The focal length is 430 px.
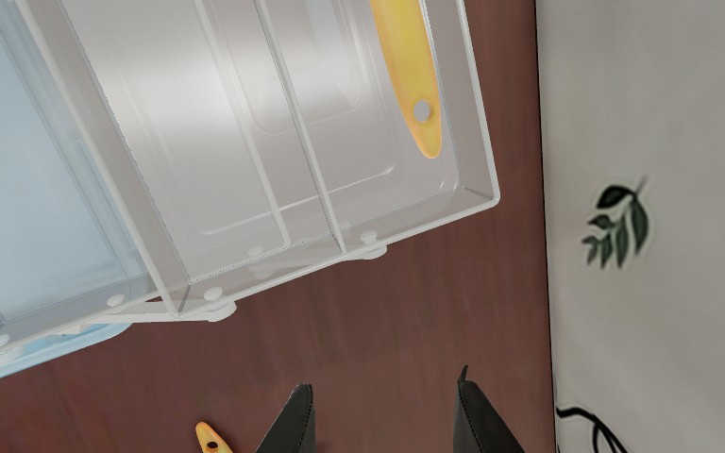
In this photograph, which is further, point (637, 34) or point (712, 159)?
point (637, 34)

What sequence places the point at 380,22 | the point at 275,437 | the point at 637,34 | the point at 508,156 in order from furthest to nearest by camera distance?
the point at 508,156, the point at 637,34, the point at 380,22, the point at 275,437

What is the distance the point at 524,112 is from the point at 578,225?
78 millimetres

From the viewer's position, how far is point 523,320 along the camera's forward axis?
0.31 metres

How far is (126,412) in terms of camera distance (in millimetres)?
258

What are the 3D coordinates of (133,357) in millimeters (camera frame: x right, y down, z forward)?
(-135, 77, 251)

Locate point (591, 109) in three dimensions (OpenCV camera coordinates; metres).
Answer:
(0.121, -0.062, 0.226)

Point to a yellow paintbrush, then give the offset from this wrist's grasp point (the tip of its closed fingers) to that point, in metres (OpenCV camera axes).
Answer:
(412,36), offset (0.011, -0.102, 0.040)

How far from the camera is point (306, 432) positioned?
3.24 inches

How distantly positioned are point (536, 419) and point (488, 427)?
1.005ft

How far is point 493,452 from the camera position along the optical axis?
0.237 feet

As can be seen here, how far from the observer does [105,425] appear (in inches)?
10.13

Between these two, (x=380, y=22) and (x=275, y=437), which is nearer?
(x=275, y=437)

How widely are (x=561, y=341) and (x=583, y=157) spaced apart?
139 mm

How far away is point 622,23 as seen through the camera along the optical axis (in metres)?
0.20

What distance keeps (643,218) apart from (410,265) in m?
0.13

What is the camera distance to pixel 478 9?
248mm

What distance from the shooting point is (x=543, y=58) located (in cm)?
25.9
